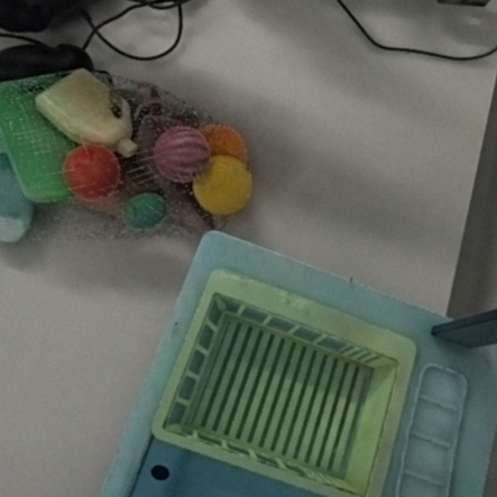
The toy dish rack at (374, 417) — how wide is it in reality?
180 mm
